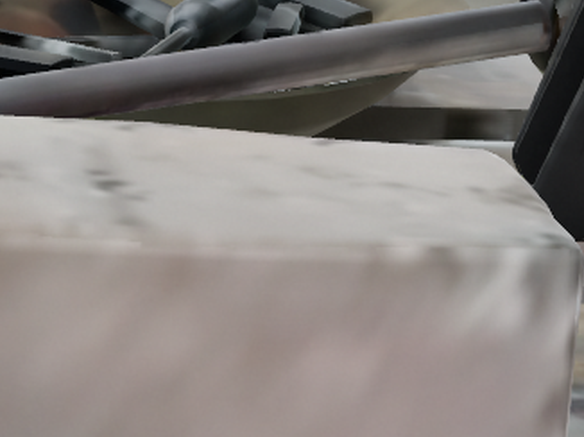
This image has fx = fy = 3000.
Q1. What's the z-distance of the spot at pixel (545, 282) from the camera?
A1. 437 millimetres

Q2. Tell me: the spot at pixel (124, 248) or the spot at pixel (543, 33), which is nearer the camera?
A2. the spot at pixel (124, 248)

Q3. how far is it the spot at pixel (421, 251) to the spot at pixel (543, 33)
A3. 206 millimetres

